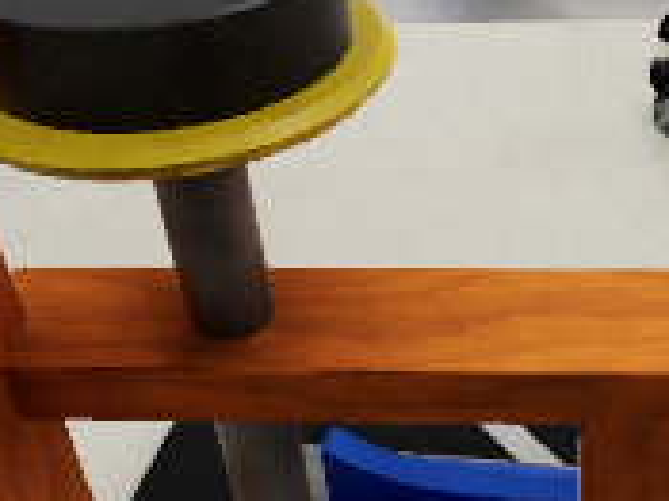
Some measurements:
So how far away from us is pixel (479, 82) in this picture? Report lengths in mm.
Approximately 472 mm.
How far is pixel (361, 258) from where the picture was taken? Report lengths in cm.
About 37.6 cm from the camera.
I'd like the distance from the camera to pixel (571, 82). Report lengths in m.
0.464 m or so.
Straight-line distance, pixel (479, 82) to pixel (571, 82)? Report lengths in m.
Straight line: 0.038 m.
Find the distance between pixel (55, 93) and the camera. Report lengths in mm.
About 103 mm.
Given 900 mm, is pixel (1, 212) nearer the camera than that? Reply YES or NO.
YES
